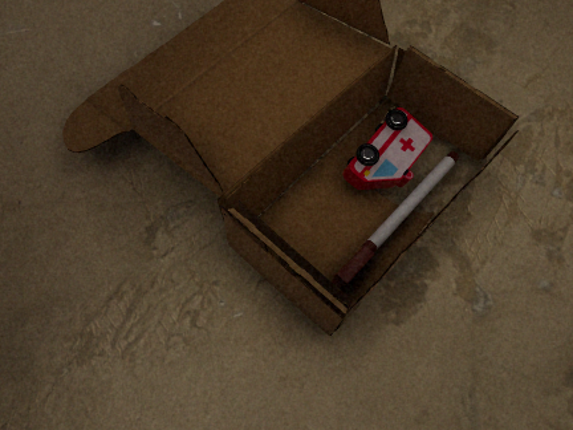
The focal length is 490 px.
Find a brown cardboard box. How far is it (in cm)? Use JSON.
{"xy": [265, 104], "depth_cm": 33.4}
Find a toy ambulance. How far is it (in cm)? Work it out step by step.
Location: (385, 169)
Endpoints: (368, 139), (413, 177)
Span in pixels = √((413 - 368)² + (177 - 139)²) = 59 px
Real span ≈ 4.1 cm
Depth = focal length × real span / span in pixels = 490 × 4.1 / 59 = 34.1 cm
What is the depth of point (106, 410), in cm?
28.5
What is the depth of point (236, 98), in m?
0.339
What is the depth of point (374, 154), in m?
0.339
